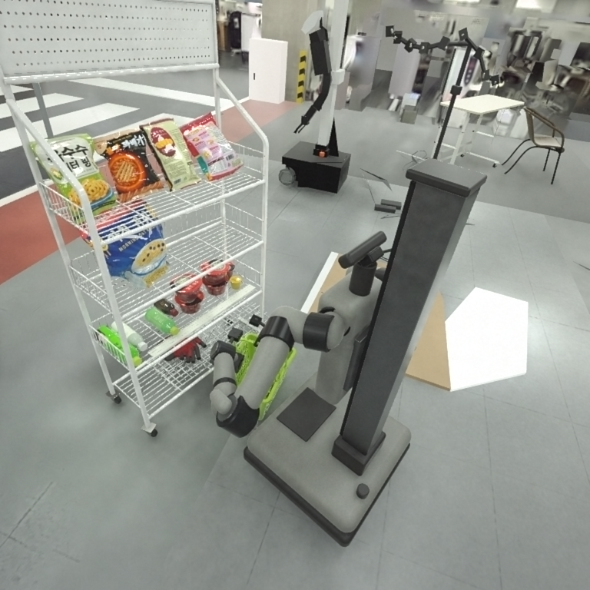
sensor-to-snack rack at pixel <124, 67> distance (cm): 111
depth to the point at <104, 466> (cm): 145
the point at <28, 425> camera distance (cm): 155
